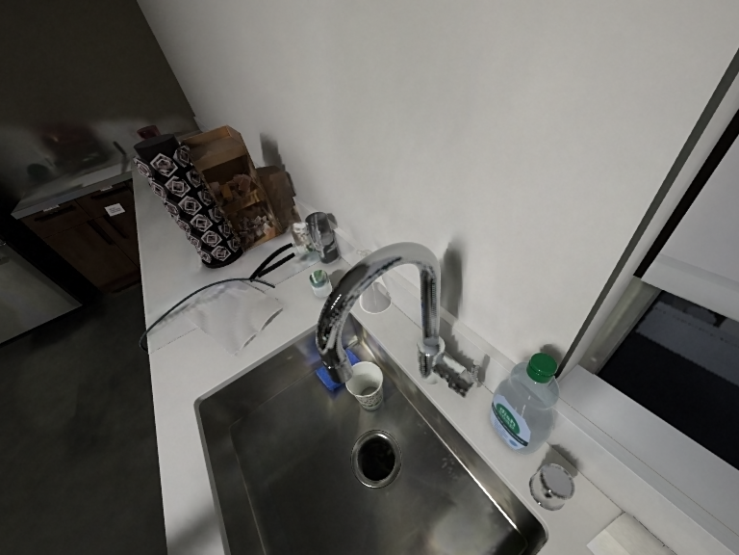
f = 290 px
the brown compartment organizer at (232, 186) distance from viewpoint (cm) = 93.4
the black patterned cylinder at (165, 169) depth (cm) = 76.4
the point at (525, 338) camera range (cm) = 43.8
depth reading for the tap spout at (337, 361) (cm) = 34.8
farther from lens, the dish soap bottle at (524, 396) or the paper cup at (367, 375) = paper cup
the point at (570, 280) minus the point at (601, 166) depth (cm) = 7.9
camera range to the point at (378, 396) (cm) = 69.0
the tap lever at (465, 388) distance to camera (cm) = 49.9
